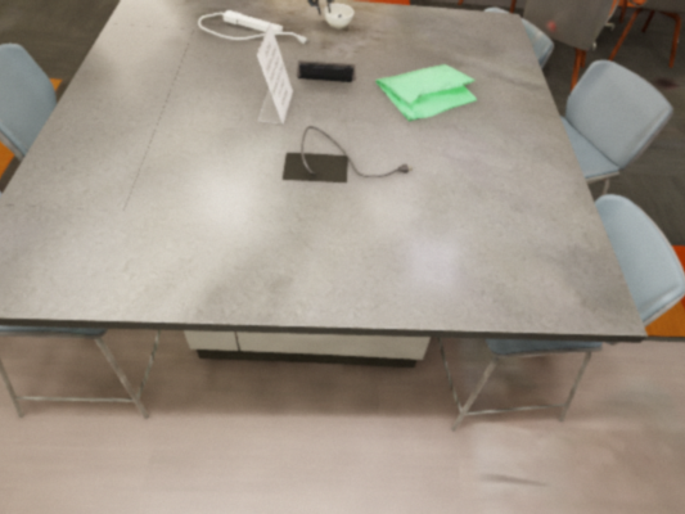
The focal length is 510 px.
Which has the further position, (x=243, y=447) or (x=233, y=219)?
(x=243, y=447)

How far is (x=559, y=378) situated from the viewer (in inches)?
90.78

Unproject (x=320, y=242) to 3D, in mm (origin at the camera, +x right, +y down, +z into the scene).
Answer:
(-61, -42, 1455)

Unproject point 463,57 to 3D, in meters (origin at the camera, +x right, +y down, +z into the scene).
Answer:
(0.510, -0.844, 2.150)

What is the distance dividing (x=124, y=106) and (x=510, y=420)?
1.947 metres

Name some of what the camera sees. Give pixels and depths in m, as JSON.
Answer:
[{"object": "green folded cloth", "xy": [413, 91], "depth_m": 1.905}, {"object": "pale blue seat", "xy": [632, 115], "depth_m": 2.274}, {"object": "white power strip", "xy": [229, 14], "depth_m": 2.172}, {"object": "white bowl", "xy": [342, 9], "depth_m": 2.255}, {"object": "paper sign", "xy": [269, 53], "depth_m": 1.693}, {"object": "black cable", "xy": [402, 167], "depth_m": 1.648}]

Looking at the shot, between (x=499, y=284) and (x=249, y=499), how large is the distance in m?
1.249

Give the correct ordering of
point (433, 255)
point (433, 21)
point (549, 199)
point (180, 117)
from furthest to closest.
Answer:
point (433, 21) → point (180, 117) → point (549, 199) → point (433, 255)

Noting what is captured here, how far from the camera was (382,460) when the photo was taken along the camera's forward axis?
6.676 ft

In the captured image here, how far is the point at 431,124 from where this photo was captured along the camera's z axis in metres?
1.840

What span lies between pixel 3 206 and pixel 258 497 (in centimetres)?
130.5

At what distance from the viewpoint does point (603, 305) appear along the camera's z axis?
1372 millimetres

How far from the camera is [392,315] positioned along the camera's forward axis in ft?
4.307

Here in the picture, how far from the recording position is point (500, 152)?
1762 mm

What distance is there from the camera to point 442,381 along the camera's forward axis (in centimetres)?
226.7

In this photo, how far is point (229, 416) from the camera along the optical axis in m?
2.115

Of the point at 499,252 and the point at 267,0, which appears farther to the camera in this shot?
the point at 267,0

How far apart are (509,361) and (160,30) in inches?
82.12
